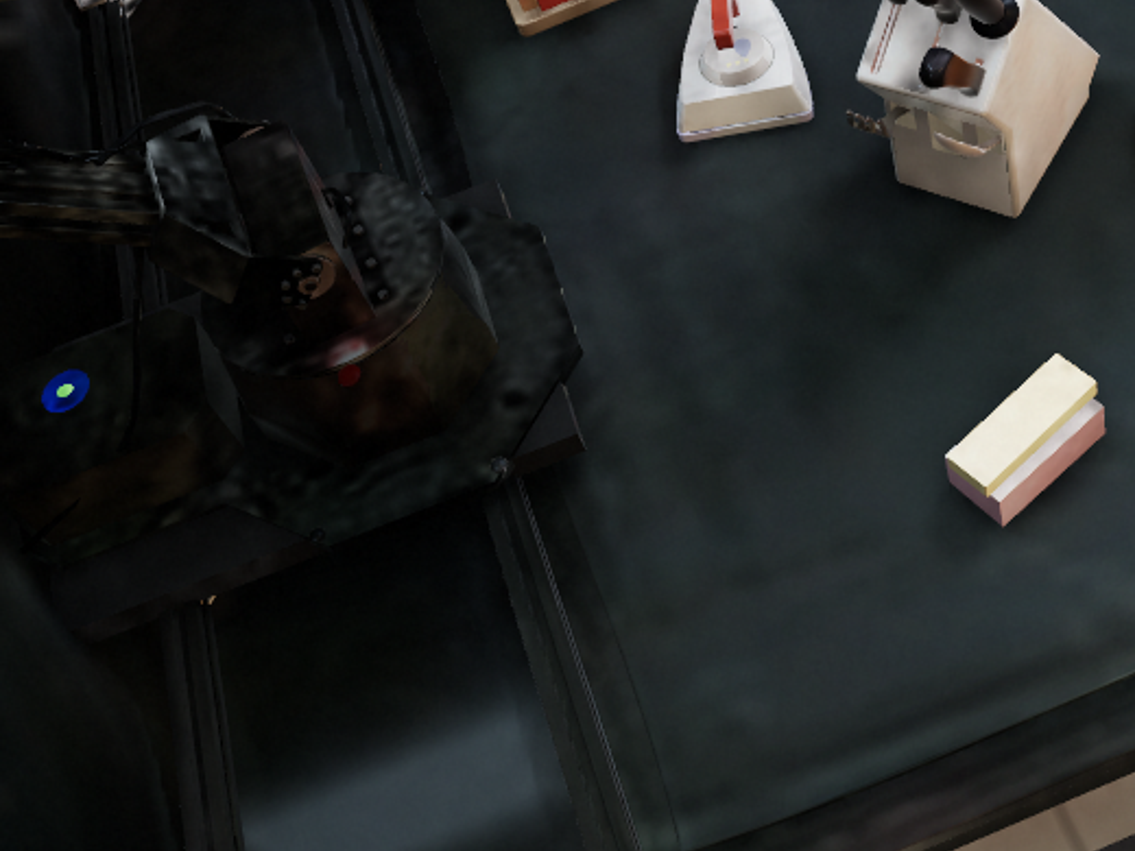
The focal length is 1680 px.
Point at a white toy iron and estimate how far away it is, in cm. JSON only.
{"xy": [741, 49], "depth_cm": 94.9}
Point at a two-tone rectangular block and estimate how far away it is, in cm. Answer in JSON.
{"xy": [1009, 476], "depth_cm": 75.9}
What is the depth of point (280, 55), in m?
1.091
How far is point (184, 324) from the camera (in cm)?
84.9
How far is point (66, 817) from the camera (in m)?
0.651
